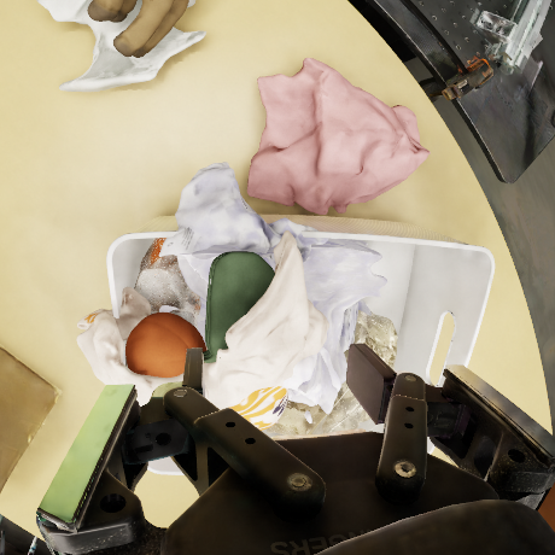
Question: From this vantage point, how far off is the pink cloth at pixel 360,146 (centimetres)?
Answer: 36.6 centimeters.

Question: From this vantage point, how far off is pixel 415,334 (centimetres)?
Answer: 49.3 centimeters.

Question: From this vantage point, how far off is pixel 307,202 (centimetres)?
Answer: 42.2 centimeters.

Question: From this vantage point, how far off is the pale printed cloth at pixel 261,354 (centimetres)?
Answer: 28.5 centimeters.

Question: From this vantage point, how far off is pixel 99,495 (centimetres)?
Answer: 6.1 centimeters.

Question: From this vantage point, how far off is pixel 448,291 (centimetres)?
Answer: 42.2 centimeters.

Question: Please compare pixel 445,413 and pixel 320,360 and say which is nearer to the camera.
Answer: Pixel 445,413.

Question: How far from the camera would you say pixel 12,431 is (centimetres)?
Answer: 36.3 centimeters.

